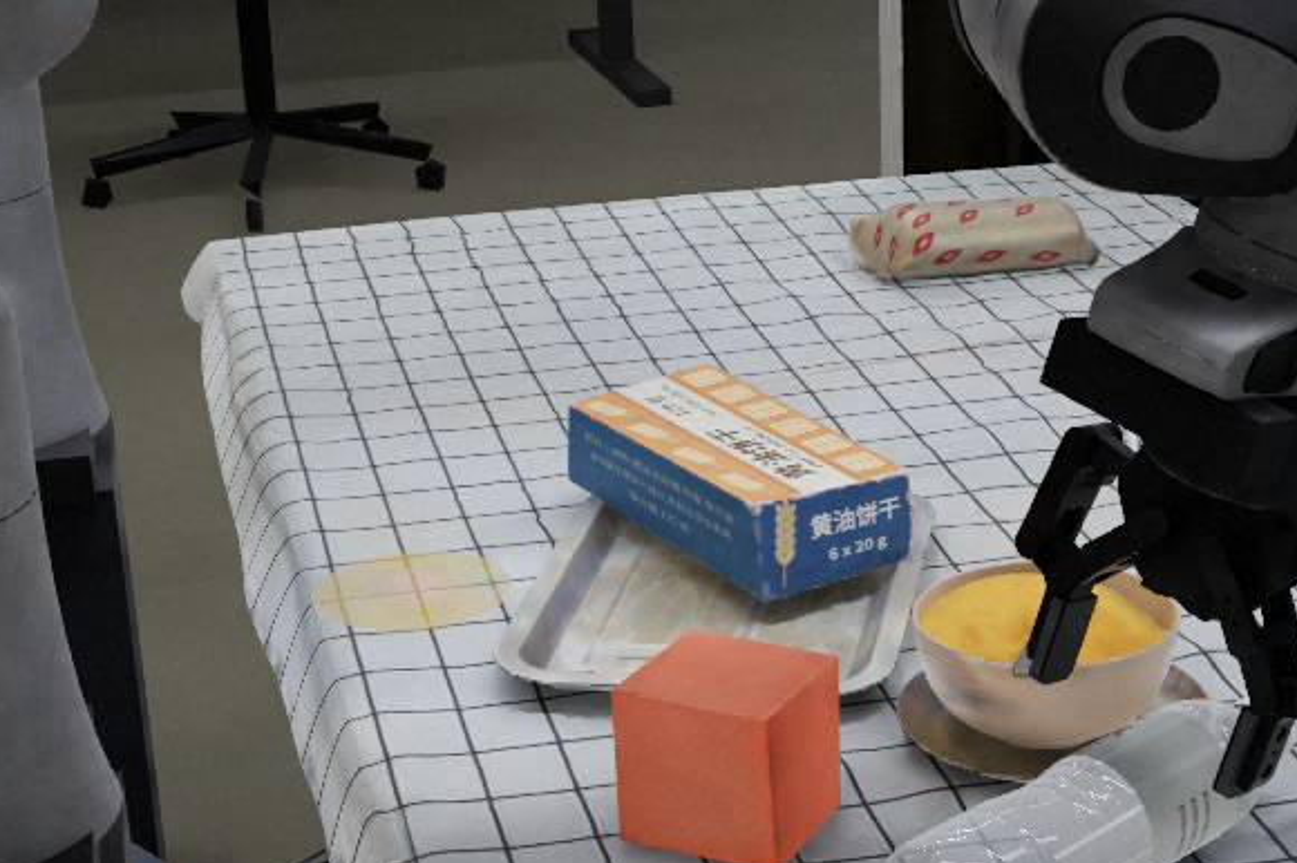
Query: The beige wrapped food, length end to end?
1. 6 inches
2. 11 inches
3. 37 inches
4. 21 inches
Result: 1
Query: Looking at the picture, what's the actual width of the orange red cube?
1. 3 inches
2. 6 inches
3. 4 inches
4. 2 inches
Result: 3
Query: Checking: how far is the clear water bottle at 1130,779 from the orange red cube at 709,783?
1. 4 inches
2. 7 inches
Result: 2
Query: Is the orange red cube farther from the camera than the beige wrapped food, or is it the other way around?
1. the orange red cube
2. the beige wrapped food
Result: 2
